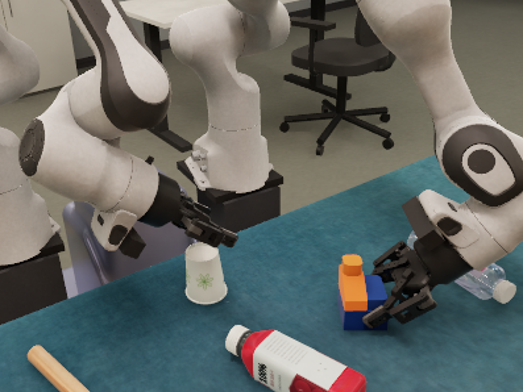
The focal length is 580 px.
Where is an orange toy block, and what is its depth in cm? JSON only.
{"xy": [358, 297], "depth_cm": 84.9}
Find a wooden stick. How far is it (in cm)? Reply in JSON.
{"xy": [63, 380], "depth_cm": 79.6}
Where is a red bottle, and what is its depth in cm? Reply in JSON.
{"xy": [312, 388], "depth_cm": 72.0}
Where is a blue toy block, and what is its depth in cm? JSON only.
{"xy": [376, 300], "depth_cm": 84.6}
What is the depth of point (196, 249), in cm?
96.0
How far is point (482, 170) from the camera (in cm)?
74.8
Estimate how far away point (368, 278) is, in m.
0.890
